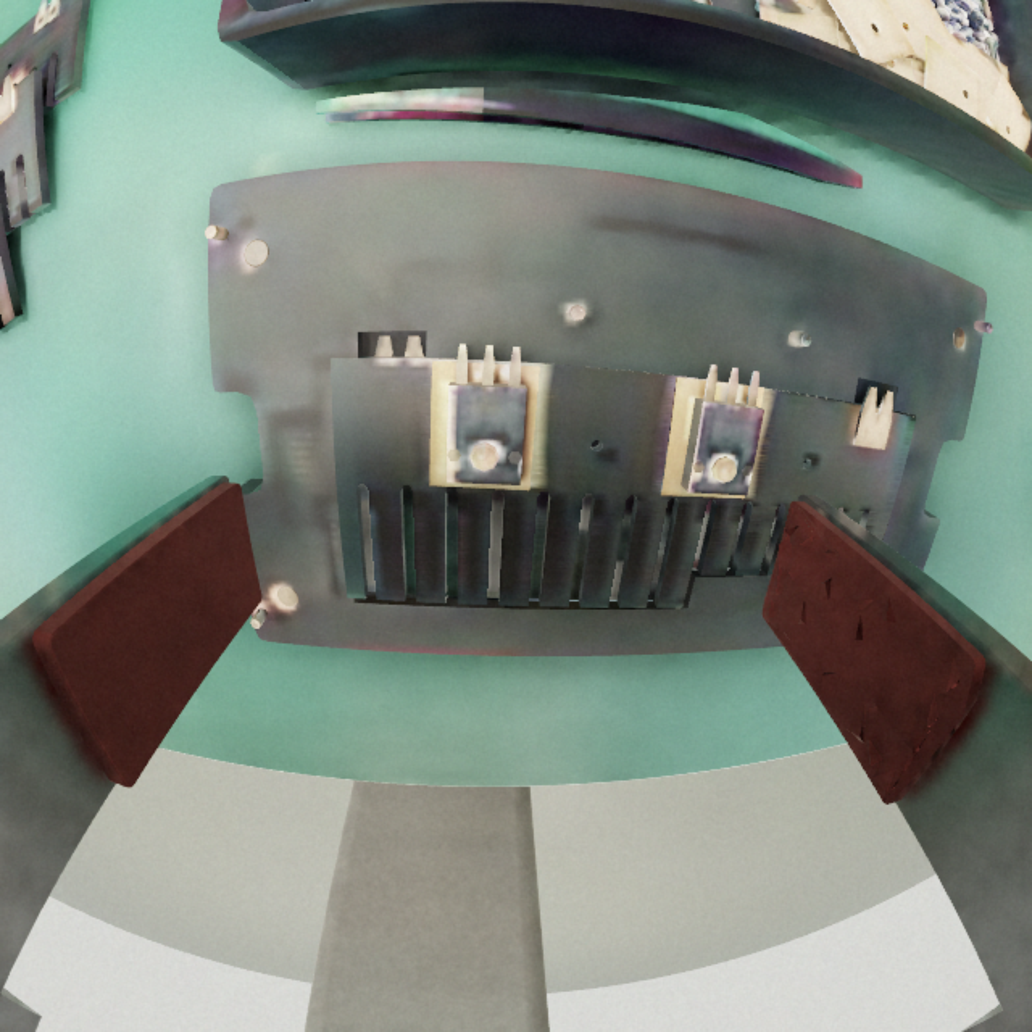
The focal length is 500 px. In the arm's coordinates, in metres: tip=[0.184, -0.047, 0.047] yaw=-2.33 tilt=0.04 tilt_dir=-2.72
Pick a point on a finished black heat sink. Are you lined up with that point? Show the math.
Finished black heat sink: at (731, 457)
Going straight down, the gripper lands at: (507, 475)
Gap right in the picture ≈ 0.051 m
Gap up in the picture ≈ 0.006 m
Picture right, in the arm's axes = (cos(yaw), sin(yaw)) = (cos(-2.33), sin(-2.33)) = (-0.688, -0.725)
Picture up, in the arm's axes = (-sin(yaw), cos(yaw)) = (0.725, -0.688)
Move = gap right × picture right + gap up × picture up = 0.051 × (-0.688, -0.725) + 0.006 × (0.725, -0.688) = (-0.031, -0.041) m
New position = tip + move = (0.184, -0.047) + (-0.031, -0.041) = (0.153, -0.088) m
Length of the move = √((-0.031)² + (-0.041)²) = 0.051 m
Lined up (within 0.02 m)? 0.051 ≥ 0.02, so no
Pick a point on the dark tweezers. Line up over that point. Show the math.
Dark tweezers: at (486, 105)
Going straight down, the gripper lands at: (507, 475)
Gap right in the picture ≈ -0.006 m
Gap up in the picture ≈ 0.082 m
Picture right, in the arm's axes = (cos(yaw), sin(yaw)) = (cos(-2.33), sin(-2.33)) = (-0.688, -0.725)
Picture up, in the arm's axes = (-sin(yaw), cos(yaw)) = (0.725, -0.688)
Move = gap right × picture right + gap up × picture up = -0.006 × (-0.688, -0.725) + 0.082 × (0.725, -0.688) = (0.064, -0.052) m
New position = tip + move = (0.184, -0.047) + (0.064, -0.052) = (0.248, -0.099) m
Length of the move = √(0.064² + (-0.052)²) = 0.082 m
Already lined up (within 0.02 m)? 0.082 ≥ 0.02, so no
